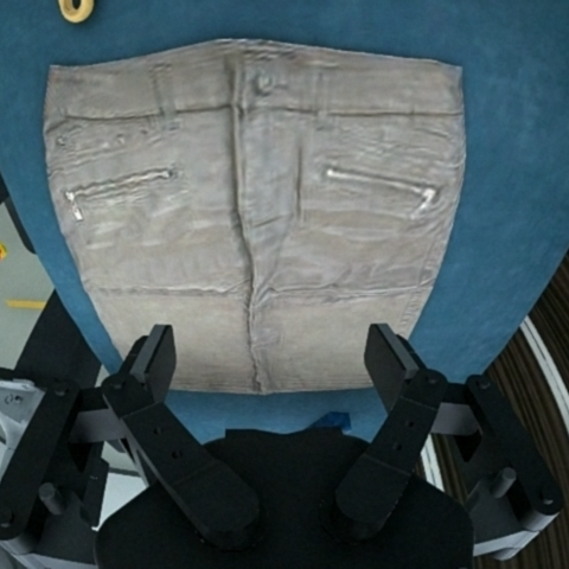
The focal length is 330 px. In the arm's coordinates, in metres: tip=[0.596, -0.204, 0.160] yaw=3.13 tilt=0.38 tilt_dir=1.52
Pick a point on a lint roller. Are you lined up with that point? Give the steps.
Lint roller: at (81, 16)
Where the gripper would land: (265, 172)
Offset right in the picture ≈ -0.137 m
Offset up in the picture ≈ 0.147 m
Picture right, in the arm's axes = (cos(yaw), sin(yaw)) = (cos(3.13), sin(3.13)) = (-1.000, 0.012)
Picture up, in the arm's axes = (-sin(yaw), cos(yaw)) = (-0.012, -1.000)
Move = offset right * picture right + offset up * picture up = -0.137 * (-1.000, 0.012) + 0.147 * (-0.012, -1.000) = (0.135, -0.149) m
Goal = tip + move = (0.596, -0.204) + (0.135, -0.149) = (0.731, -0.353) m
Distance to move = sqrt(0.135^2 + (-0.149)^2) = 0.201 m
Lined up (within 0.02 m)? 0.201 >= 0.02, so no
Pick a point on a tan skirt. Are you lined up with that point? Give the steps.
Tan skirt: at (332, 159)
Where the gripper would land: (265, 172)
Offset right in the picture ≈ 0.057 m
Offset up in the picture ≈ 0.014 m
Picture right, in the arm's axes = (cos(yaw), sin(yaw)) = (cos(3.13), sin(3.13)) = (-1.000, 0.012)
Picture up, in the arm's axes = (-sin(yaw), cos(yaw)) = (-0.012, -1.000)
Move = offset right * picture right + offset up * picture up = 0.057 * (-1.000, 0.012) + 0.014 * (-0.012, -1.000) = (-0.057, -0.013) m
Goal = tip + move = (0.596, -0.204) + (-0.057, -0.013) = (0.539, -0.217) m
Distance to move = sqrt((-0.057)^2 + (-0.013)^2) = 0.058 m
Lined up (within 0.02 m)? 0.058 >= 0.02, so no
